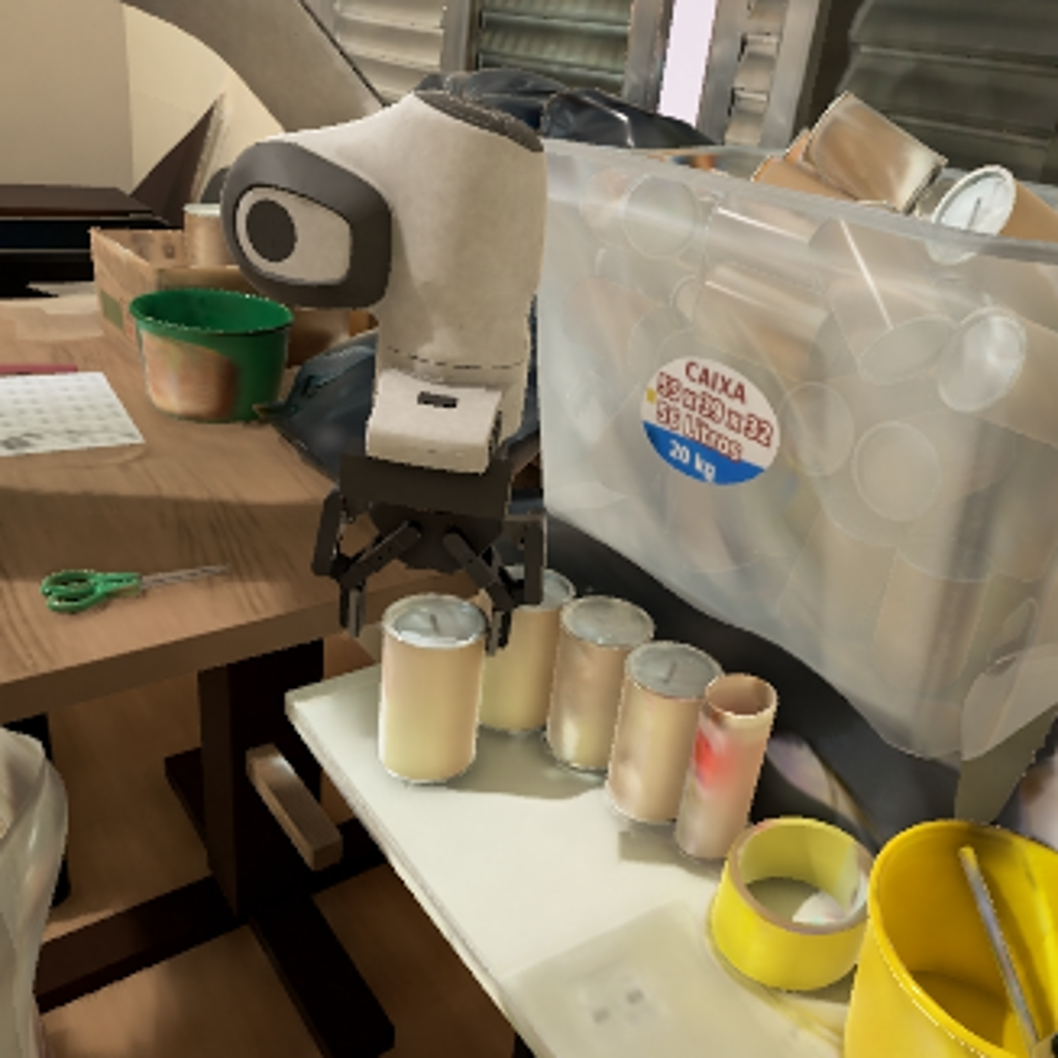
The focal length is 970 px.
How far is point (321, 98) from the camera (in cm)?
60.7
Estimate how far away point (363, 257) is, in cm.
50.5
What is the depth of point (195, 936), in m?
1.309
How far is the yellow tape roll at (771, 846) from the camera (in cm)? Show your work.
Physical span ≈ 10.5 cm
Edges: (773, 986), (815, 819)
Span in pixels = sqrt((815 - 773)^2 + (986 - 819)^2) = 172 px
Distance from the camera = focal length * physical span / span in pixels = 970 * 10.5 / 172 = 59.2 cm
